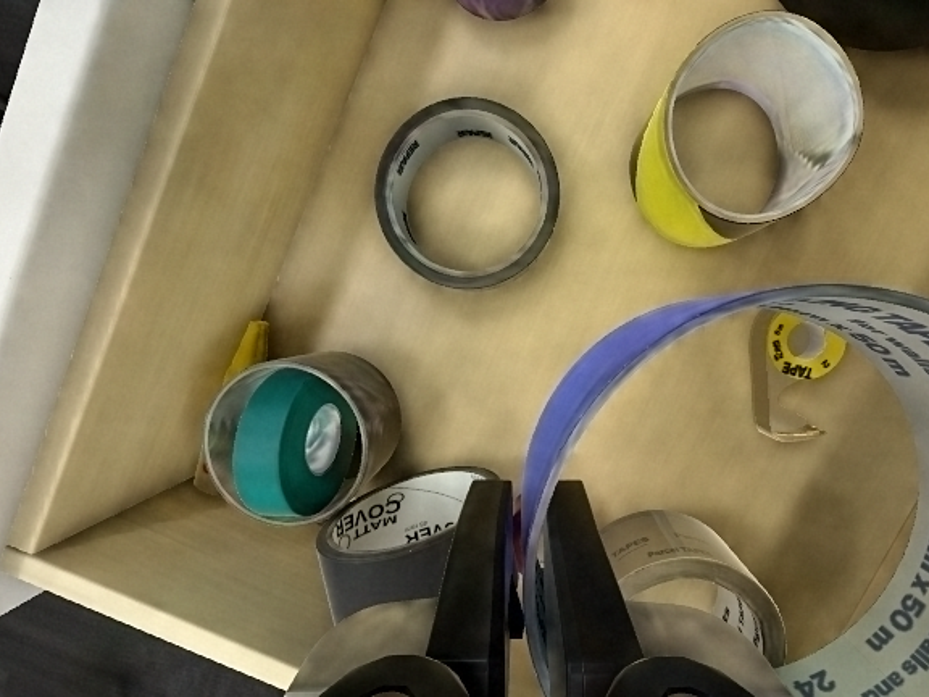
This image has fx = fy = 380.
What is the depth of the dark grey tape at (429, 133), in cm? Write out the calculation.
Real size ≈ 9.5 cm
Edges: (425, 278), (510, 108)
Apparent size = √((510 - 425)² + (278 - 108)²) = 190 px
Depth = focal length · real size / apparent size = 380 · 9.5 / 190 = 19.0 cm
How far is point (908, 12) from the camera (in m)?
0.181
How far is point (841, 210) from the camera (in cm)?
21.6
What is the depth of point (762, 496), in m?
0.231
